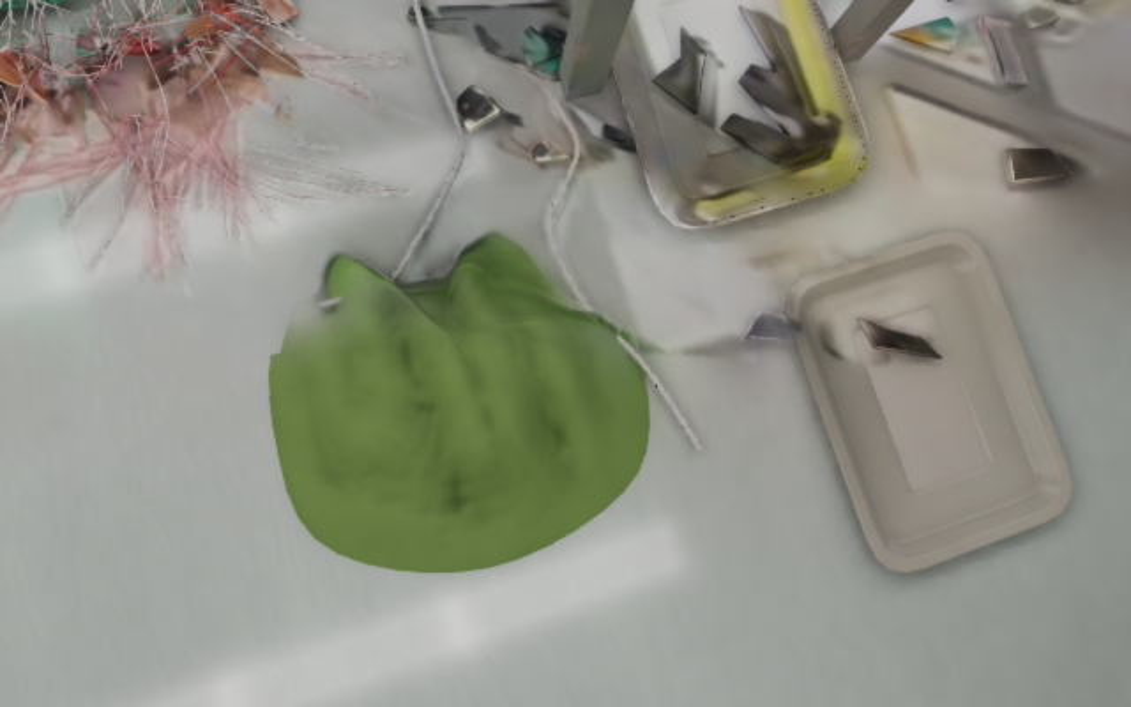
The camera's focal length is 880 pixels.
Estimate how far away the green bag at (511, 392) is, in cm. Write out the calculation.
True size ≈ 28.7 cm
Opposite edges: (274, 432), (643, 370)
Apparent size = sqrt((643 - 274)^2 + (432 - 370)^2) = 374 px
Distance from the camera = focal length * true size / apparent size = 880 * 28.7 / 374 = 67.5 cm
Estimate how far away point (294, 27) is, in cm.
71.4
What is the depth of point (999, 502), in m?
0.722
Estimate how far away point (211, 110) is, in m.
0.696
